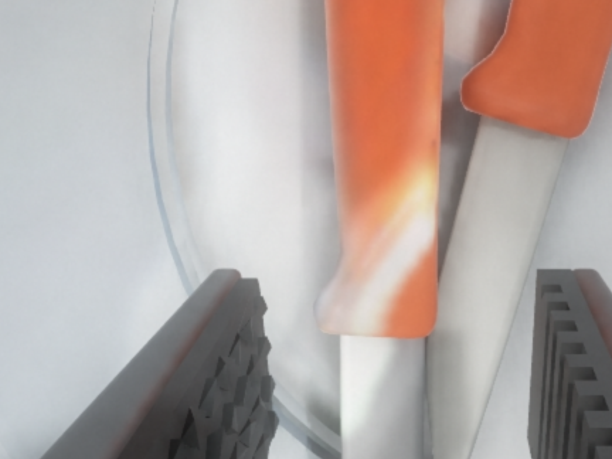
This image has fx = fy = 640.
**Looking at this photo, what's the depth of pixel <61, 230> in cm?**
About 10.9 centimeters.

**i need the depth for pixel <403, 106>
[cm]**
Somewhere near 8.4 centimeters.

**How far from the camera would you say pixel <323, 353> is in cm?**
Approximately 11.6 centimeters.

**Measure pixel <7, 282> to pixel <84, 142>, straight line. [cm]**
2.4 centimeters

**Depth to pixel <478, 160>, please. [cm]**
Maybe 9.4 centimeters.

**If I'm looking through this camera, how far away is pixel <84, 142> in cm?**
About 10.8 centimeters.

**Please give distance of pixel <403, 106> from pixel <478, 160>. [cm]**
About 1.8 centimeters apart.

